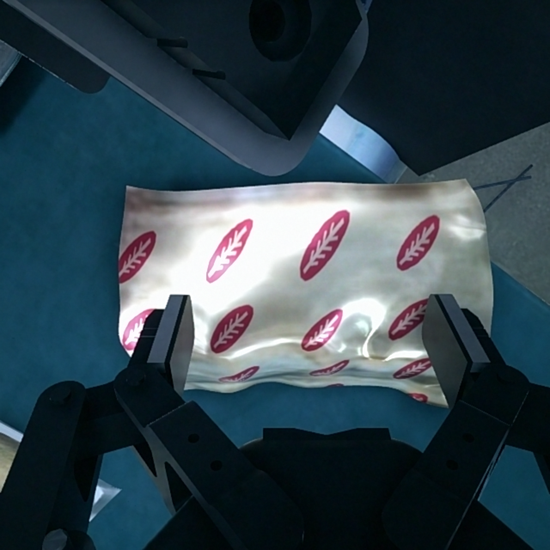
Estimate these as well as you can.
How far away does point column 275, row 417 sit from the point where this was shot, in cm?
21.9 cm
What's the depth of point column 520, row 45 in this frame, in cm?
25.5 cm
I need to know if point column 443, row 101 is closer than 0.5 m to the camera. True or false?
true
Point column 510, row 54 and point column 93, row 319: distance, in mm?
271 mm
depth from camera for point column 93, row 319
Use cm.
21.5 cm
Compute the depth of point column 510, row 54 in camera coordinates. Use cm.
26.7 cm
